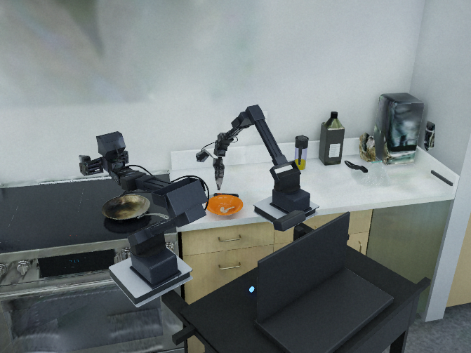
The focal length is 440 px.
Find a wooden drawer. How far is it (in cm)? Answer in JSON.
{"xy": [248, 234], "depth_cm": 204.8}
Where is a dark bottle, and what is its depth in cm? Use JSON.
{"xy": [334, 128], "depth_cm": 240.4}
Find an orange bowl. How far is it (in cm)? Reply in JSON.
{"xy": [214, 207], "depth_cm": 203.3}
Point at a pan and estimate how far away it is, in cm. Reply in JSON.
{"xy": [116, 211], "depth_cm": 198.3}
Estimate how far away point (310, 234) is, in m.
1.204
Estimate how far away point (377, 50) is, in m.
2.429
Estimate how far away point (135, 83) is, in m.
2.165
